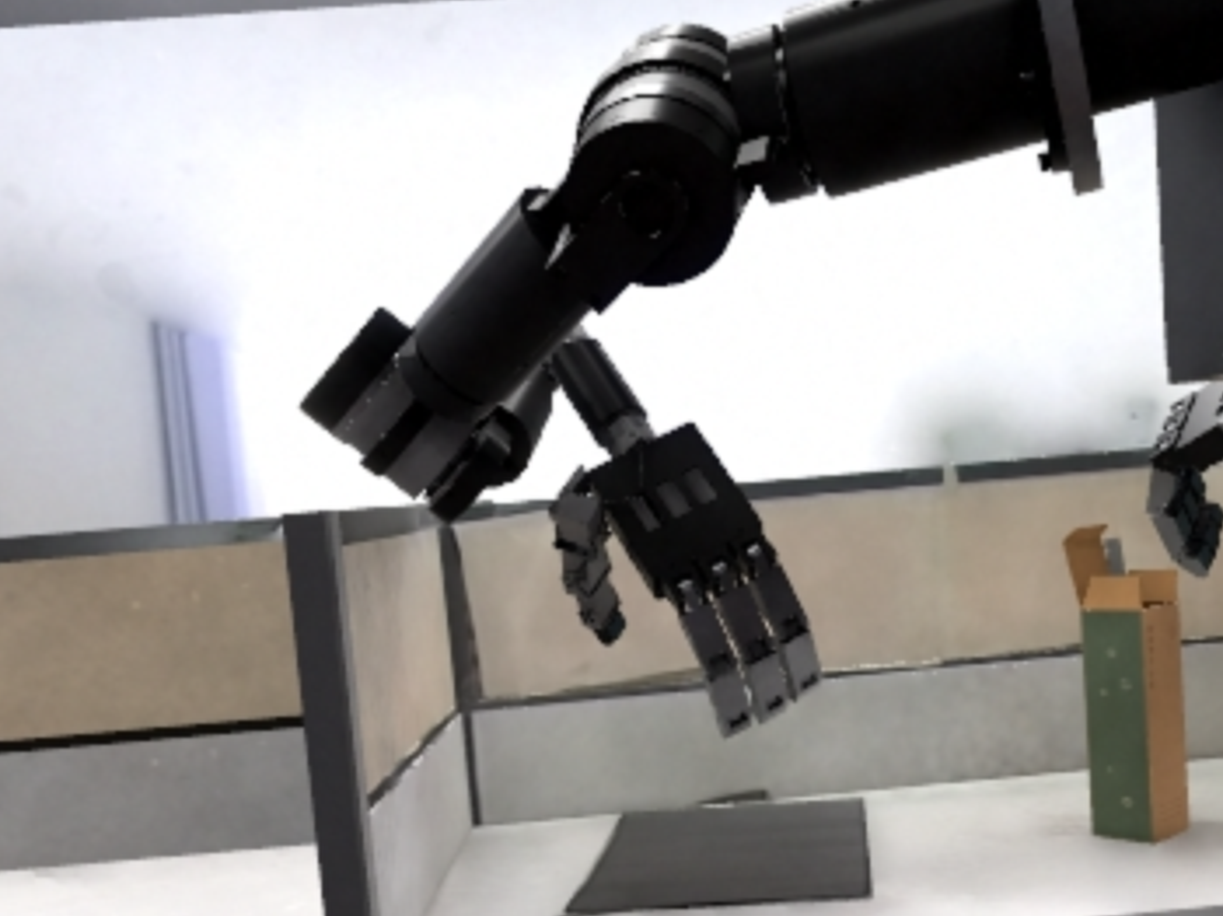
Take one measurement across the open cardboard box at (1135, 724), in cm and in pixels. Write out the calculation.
True size ≈ 23.5 cm
Edge pixels: (1121, 577), (1147, 842)
Size in pixels = √((1147 - 1121)² + (842 - 577)²) = 266 px
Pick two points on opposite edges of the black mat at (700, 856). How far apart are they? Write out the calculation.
True size ≈ 25.6 cm
Edge pixels: (594, 862), (870, 848)
Size in pixels = √((870 - 594)² + (862 - 848)²) = 276 px
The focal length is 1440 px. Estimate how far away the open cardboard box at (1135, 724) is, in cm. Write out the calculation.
Distance = focal length · true size / size in pixels = 1440 · 23.5 / 266 = 127.2 cm
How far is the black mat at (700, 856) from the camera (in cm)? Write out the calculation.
Distance = focal length · true size / size in pixels = 1440 · 25.6 / 276 = 133.6 cm
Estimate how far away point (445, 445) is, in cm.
101.1
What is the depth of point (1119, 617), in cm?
126.7
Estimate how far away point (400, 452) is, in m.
1.00
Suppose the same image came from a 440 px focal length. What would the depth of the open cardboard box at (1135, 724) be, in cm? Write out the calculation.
Distance = focal length · true size / size in pixels = 440 · 23.5 / 266 = 38.9 cm
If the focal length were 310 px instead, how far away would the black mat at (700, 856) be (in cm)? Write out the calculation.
Distance = focal length · true size / size in pixels = 310 · 25.6 / 276 = 28.8 cm
